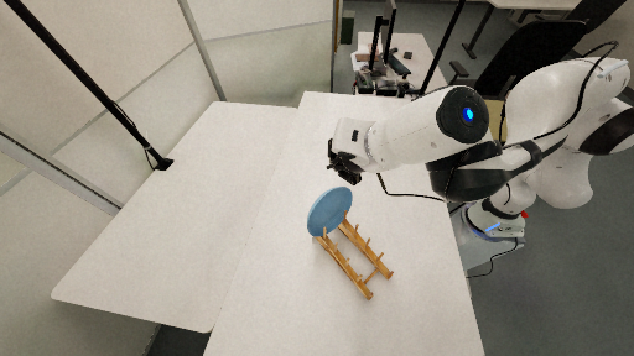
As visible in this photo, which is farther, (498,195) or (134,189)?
(134,189)

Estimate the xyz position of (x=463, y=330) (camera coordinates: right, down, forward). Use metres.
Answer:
(0.446, 0.465, 0.613)

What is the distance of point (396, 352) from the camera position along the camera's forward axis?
1.914 ft

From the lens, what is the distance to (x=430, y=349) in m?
0.588

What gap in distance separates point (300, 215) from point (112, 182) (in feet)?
2.700

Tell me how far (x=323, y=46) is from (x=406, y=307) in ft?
5.960

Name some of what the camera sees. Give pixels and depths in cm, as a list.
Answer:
- blue plate (332, 215): 73.0 cm
- wooden plate rack (363, 245): 72.0 cm

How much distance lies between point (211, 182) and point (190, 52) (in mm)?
880

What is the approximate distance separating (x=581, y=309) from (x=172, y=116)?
9.075ft

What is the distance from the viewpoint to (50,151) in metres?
0.670

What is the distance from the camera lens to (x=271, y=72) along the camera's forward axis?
1.622 m

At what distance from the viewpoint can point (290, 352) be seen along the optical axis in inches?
23.05

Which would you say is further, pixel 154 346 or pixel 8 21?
pixel 154 346

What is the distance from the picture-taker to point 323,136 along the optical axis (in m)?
1.157

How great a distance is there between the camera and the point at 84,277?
716 millimetres

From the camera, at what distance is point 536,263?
1.443m

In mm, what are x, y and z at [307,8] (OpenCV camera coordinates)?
(-65, -1193, 1412)

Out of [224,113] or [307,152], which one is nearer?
[307,152]
